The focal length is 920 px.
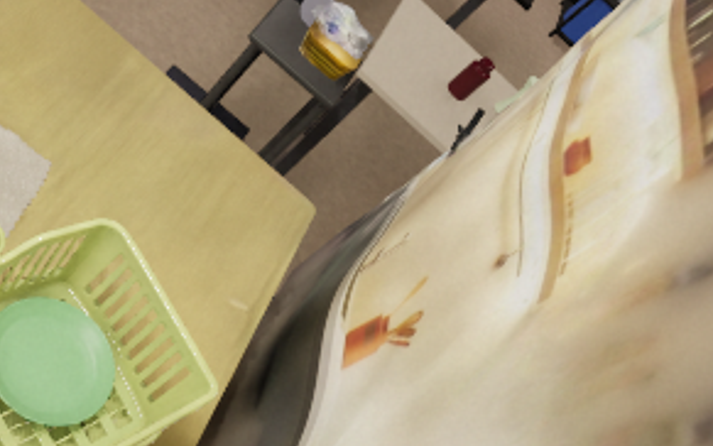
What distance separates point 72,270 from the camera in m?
1.24

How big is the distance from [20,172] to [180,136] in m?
0.34

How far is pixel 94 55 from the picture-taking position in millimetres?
1598

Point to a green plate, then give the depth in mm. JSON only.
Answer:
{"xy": [52, 381], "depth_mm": 1162}

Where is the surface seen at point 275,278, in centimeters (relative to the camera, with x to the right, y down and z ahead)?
(-14.3, 9.6, 159.5)

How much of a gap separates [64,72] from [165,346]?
0.52 meters

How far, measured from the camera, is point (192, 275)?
4.849 ft

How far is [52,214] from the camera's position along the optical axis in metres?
1.36

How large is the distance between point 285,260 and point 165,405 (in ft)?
1.57

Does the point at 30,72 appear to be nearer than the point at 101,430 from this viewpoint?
No

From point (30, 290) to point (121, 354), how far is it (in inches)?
5.93

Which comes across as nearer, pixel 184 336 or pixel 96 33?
pixel 184 336

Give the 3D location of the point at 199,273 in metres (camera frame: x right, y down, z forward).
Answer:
(-0.258, 0.082, 1.491)

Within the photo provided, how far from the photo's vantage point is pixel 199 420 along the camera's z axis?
4.411 feet

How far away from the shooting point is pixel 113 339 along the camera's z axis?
1241 millimetres

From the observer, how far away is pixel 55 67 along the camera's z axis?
1.52 m

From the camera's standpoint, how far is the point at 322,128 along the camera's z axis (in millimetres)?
2501

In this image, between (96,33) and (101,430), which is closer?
(101,430)
